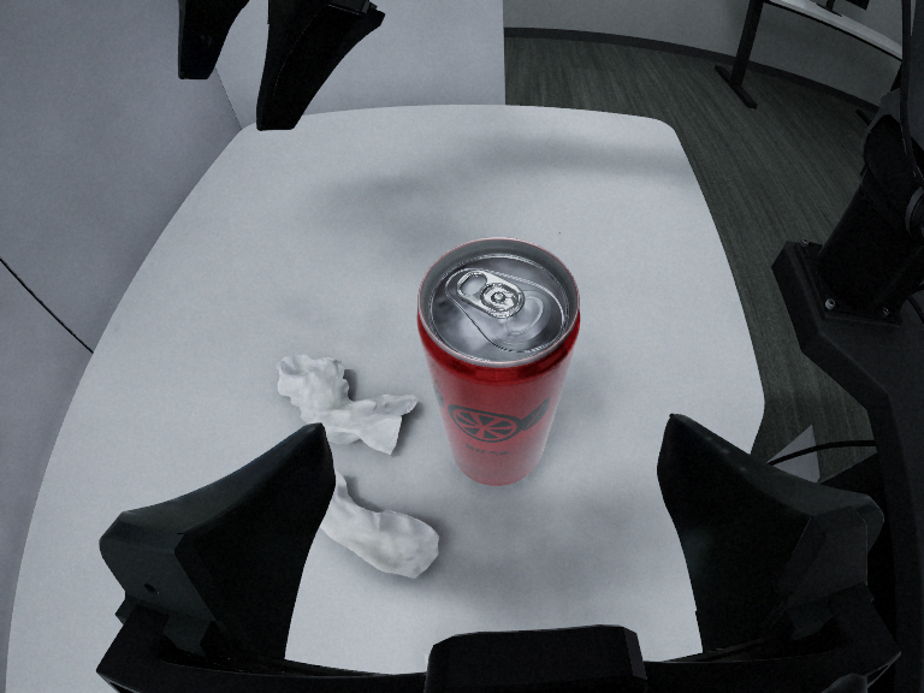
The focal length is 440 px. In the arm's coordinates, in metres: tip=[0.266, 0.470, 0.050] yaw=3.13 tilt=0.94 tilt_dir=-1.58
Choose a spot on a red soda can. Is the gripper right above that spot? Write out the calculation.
Red soda can: pixel (490, 353)
Going straight down, the gripper lands at: (494, 523)
Gap right in the image ≈ 0.000 m
Gap up in the image ≈ 0.029 m
Image right, in the arm's axes = (cos(yaw), sin(yaw)) = (cos(3.13), sin(3.13)) = (-1.000, 0.012)
Image up, in the arm's axes = (-sin(yaw), cos(yaw)) = (-0.012, -1.000)
Move = gap right × image right + gap up × image up = 0.000 × (-1.000, 0.012) + 0.029 × (-0.012, -1.000) = (0.000, -0.029) m
New position = tip + move = (0.266, 0.470) + (0.000, -0.029) = (0.266, 0.441) m
Distance to move = √(0.000² + (-0.029)²) = 0.029 m
Lined up (within 0.02 m)? 0.029 ≥ 0.02, so no
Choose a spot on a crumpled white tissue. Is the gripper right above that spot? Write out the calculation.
Crumpled white tissue: pixel (344, 517)
Going straight down, the gripper lands at: (494, 523)
Gap right in the image ≈ -0.080 m
Gap up in the image ≈ -0.004 m
Image right, in the arm's axes = (cos(yaw), sin(yaw)) = (cos(3.13), sin(3.13)) = (-1.000, 0.012)
Image up, in the arm's axes = (-sin(yaw), cos(yaw)) = (-0.012, -1.000)
Move = gap right × image right + gap up × image up = -0.080 × (-1.000, 0.012) + (-0.004) × (-0.012, -1.000) = (0.080, 0.003) m
New position = tip + move = (0.266, 0.470) + (0.080, 0.003) = (0.346, 0.473) m
Distance to move = √(0.080² + 0.003²) = 0.080 m
Lined up (within 0.02 m)? 0.080 ≥ 0.02, so no
